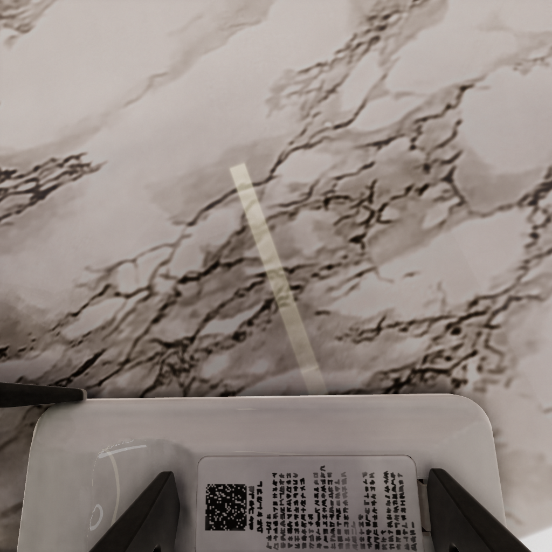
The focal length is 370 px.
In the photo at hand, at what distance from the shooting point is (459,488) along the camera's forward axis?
0.266ft

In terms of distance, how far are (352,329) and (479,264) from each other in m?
0.05

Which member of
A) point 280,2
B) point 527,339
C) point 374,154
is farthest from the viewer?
point 280,2

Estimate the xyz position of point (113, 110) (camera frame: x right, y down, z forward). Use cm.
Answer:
(-6.8, -7.0, 15.7)

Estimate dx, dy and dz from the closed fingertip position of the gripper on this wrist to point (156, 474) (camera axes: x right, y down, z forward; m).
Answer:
(-0.039, 0.001, 0.008)

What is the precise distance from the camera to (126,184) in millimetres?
147

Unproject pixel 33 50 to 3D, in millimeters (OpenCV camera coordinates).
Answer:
(-109, -102, 168)

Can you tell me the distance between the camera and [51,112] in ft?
0.52

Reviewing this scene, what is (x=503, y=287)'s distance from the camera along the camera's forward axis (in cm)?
12.8

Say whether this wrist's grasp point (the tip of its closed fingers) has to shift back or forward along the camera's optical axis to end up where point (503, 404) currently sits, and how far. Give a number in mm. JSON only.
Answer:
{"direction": "forward", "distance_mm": 25}

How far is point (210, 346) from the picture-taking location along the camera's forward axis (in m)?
0.13

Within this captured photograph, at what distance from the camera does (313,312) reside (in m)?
0.13

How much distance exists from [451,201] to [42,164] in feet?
0.53

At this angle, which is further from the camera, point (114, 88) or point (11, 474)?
point (114, 88)

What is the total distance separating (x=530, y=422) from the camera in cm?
11.7

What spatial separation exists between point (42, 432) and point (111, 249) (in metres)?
0.07

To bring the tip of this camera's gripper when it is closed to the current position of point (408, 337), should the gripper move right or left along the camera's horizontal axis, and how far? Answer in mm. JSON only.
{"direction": "right", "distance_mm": 39}

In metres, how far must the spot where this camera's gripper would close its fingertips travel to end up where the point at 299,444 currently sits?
0.01

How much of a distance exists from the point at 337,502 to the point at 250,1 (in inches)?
7.68

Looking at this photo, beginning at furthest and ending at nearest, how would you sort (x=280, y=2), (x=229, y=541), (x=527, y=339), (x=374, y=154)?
(x=280, y=2) > (x=374, y=154) > (x=527, y=339) > (x=229, y=541)

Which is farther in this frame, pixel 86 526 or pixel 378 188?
pixel 378 188

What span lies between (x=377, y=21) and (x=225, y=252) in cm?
11.9

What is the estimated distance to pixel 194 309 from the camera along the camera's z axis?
0.13m

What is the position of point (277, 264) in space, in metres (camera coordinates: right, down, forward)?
(0.000, -0.004, 0.135)

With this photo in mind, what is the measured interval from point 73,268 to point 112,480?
0.08 m

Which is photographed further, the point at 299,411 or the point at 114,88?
the point at 114,88

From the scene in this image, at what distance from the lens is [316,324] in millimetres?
129
